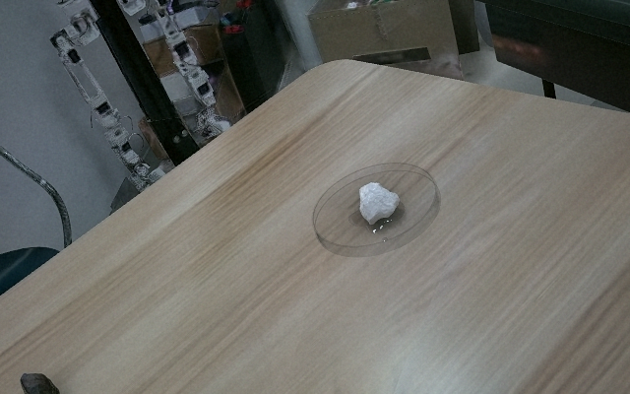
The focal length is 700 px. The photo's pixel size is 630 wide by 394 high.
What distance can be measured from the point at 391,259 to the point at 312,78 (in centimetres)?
30.1

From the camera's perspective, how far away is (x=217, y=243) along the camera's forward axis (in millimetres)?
538

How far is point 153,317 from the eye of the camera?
49.4cm

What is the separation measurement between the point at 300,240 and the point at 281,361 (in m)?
0.109

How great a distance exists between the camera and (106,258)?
0.574m

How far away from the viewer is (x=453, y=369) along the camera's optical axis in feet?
1.226

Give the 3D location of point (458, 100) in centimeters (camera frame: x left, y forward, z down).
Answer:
(-11.8, 58.1, -7.9)

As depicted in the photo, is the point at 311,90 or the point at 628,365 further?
the point at 311,90

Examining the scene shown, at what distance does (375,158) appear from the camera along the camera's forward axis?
0.557 metres

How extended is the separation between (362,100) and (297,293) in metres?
0.235

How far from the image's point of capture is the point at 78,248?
1.975 ft

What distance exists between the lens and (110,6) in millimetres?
1813

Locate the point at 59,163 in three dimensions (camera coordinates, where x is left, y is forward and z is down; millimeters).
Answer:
(682, 1880, -91)

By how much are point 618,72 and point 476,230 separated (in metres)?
0.331

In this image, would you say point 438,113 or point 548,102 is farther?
point 438,113

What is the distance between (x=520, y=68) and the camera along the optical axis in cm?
82.8

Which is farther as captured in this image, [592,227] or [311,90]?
[311,90]

